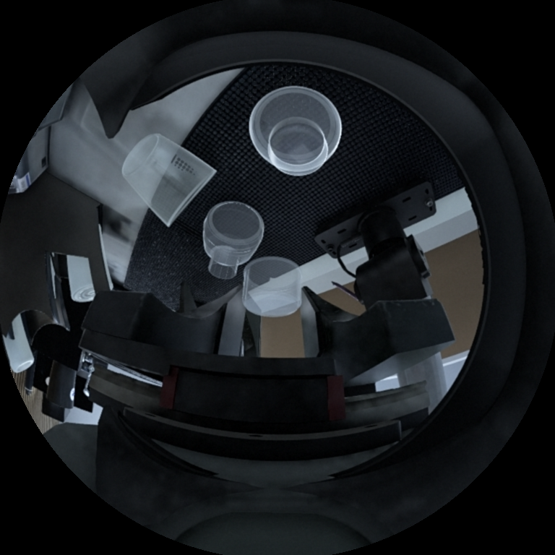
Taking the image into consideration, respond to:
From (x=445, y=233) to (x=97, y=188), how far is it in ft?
6.687

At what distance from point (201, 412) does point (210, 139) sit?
0.840 ft

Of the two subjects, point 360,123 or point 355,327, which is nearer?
point 355,327

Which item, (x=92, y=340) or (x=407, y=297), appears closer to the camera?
(x=92, y=340)

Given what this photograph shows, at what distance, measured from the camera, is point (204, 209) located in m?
0.278

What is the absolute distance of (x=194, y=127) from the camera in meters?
0.168

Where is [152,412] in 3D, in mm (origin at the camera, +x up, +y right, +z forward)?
(-27, -25, 26)

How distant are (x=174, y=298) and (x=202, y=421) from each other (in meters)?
0.624

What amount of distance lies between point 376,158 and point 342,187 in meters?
0.065

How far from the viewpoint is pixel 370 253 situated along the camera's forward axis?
0.229 meters

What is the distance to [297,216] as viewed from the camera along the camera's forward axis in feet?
0.939

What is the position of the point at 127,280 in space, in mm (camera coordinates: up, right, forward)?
(-10, -482, 497)

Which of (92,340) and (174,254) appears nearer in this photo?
(92,340)

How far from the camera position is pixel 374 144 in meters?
0.177

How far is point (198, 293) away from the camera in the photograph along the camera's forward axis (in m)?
0.519

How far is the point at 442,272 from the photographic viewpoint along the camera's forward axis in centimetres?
123.9

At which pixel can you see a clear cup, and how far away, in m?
(152,179), 0.153 m

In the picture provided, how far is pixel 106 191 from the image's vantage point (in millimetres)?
235
